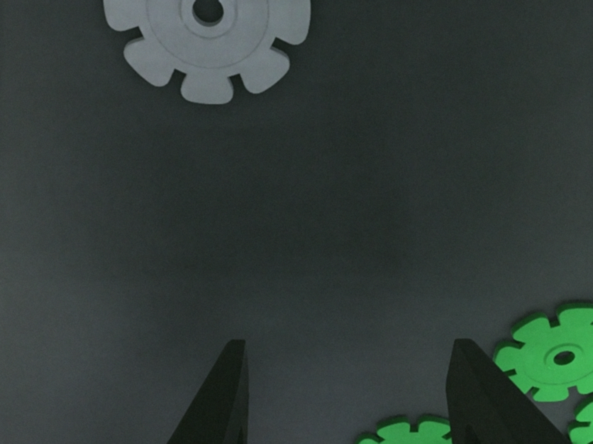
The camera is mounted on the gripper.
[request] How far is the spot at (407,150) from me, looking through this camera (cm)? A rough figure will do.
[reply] 12
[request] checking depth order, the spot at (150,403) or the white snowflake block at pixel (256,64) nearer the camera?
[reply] white snowflake block at pixel (256,64)
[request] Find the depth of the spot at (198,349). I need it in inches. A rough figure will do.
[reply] 6
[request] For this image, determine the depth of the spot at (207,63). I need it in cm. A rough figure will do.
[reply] 11
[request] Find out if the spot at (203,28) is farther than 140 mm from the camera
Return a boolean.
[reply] false
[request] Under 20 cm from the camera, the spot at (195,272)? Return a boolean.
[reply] true
